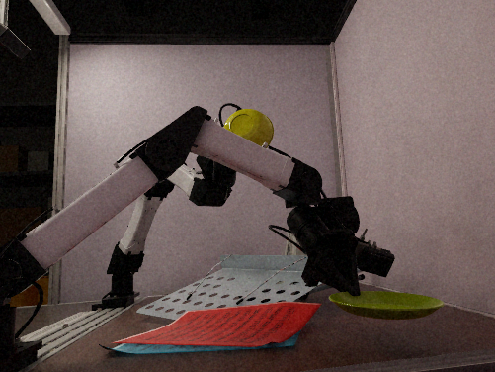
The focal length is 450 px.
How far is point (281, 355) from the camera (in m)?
0.606
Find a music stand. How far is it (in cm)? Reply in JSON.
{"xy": [249, 274], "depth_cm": 110.7}
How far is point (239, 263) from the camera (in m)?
1.171
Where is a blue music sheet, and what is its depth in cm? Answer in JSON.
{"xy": [123, 346], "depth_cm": 72.4}
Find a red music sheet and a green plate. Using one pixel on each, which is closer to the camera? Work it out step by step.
Red music sheet: pixel (224, 322), depth ≈ 82.2 cm
Green plate: pixel (418, 305), depth ≈ 65.4 cm
Compare the depths: 65.4 < 82.2
Closer to the camera: green plate
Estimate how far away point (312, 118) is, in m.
1.779
